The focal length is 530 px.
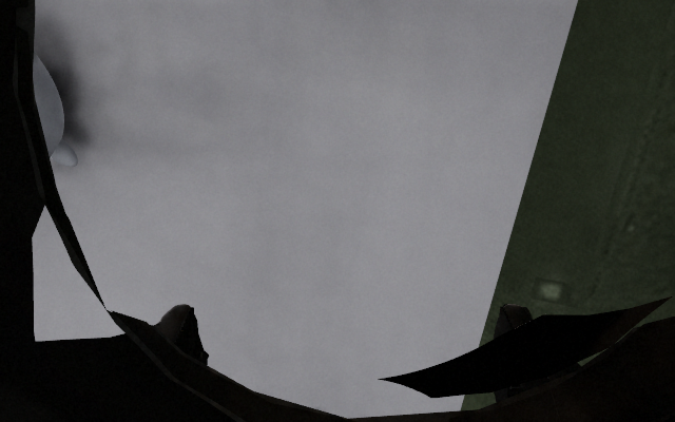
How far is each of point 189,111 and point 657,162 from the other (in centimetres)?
85.9

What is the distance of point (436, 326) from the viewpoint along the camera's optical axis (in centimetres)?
38.4

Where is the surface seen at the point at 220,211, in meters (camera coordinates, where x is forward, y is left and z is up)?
(0.372, 0.081, 0.000)

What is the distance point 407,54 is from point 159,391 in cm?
34.8

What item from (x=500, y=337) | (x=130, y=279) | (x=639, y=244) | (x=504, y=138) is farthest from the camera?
(x=639, y=244)

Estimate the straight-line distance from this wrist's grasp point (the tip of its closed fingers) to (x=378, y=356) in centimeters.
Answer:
29.0

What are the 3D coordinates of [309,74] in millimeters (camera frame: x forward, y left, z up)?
(351, 18, 90)

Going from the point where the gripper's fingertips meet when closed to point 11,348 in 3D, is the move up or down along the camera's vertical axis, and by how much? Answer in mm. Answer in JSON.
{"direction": "up", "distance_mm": 19}

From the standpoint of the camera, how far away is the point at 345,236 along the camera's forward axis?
1.223 feet

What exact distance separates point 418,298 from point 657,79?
75.3 cm

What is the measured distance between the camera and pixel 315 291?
15.04 inches

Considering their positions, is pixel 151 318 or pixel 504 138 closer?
pixel 504 138

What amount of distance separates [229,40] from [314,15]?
58mm

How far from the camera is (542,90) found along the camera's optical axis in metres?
0.348

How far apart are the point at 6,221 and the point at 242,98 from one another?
1.148 feet

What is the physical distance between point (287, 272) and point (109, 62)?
18.6 centimetres

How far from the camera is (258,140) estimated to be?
1.185 ft

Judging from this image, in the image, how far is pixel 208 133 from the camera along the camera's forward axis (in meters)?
0.361

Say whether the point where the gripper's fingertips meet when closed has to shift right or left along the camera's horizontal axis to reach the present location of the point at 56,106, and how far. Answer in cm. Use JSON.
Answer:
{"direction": "left", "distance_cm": 17.2}

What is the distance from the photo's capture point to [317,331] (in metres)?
0.388

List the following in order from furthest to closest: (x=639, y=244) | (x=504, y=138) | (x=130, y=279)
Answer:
(x=639, y=244)
(x=130, y=279)
(x=504, y=138)

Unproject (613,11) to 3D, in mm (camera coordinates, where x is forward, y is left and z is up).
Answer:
(871, -451, 327)

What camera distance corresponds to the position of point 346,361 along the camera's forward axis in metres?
0.392

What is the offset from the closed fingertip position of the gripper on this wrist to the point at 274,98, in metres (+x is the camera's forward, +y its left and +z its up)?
(0.241, 0.044, 0.099)

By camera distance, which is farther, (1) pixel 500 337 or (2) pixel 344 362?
(2) pixel 344 362

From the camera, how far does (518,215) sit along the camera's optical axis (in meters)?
0.945

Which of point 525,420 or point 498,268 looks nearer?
point 525,420
